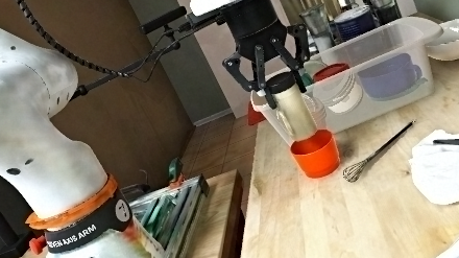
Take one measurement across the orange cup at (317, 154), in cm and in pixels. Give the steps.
Physical span: about 6.7 cm
Edge pixels: (298, 164), (336, 146)
Span in pixels = sqrt((336 - 298)^2 + (164 - 146)^2) = 42 px
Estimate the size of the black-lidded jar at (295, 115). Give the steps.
Physical span: about 8.7 cm
Edge pixels: (283, 90), (306, 138)
Span in pixels = sqrt((306 - 283)^2 + (138 - 90)^2) = 53 px
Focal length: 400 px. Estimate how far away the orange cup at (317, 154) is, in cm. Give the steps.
Distance from the camera = focal length * physical span / span in pixels = 400 * 6.7 / 42 = 63.8 cm
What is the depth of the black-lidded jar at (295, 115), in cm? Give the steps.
Distance from the camera = focal length * physical span / span in pixels = 400 * 8.7 / 53 = 65.7 cm
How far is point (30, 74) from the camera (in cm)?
54.3
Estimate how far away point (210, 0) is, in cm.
51.4
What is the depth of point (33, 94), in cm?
52.9
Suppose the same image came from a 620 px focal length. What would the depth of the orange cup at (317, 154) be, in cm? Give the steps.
Distance from the camera = focal length * physical span / span in pixels = 620 * 6.7 / 42 = 98.9 cm
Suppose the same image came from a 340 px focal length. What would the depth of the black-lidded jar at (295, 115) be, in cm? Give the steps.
Distance from the camera = focal length * physical span / span in pixels = 340 * 8.7 / 53 = 55.8 cm
